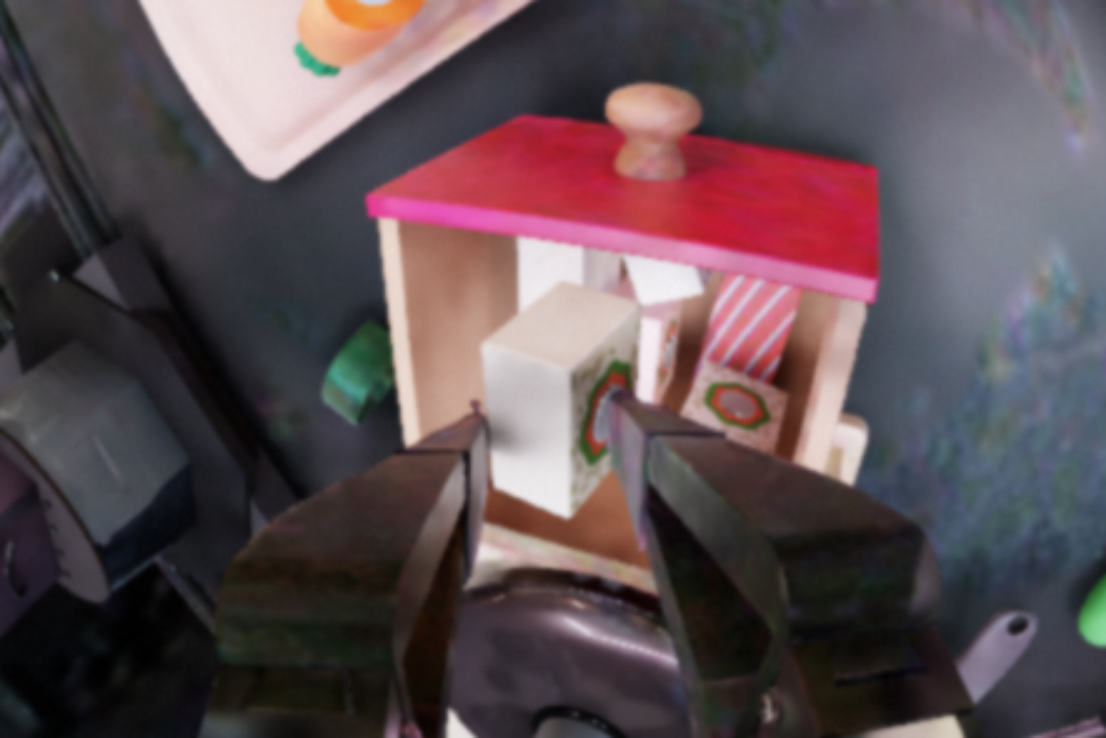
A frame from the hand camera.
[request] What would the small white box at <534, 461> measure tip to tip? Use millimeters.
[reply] Around 45 mm long.
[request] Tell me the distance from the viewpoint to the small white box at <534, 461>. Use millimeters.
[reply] About 146 mm from the camera.
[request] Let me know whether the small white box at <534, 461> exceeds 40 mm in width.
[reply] No
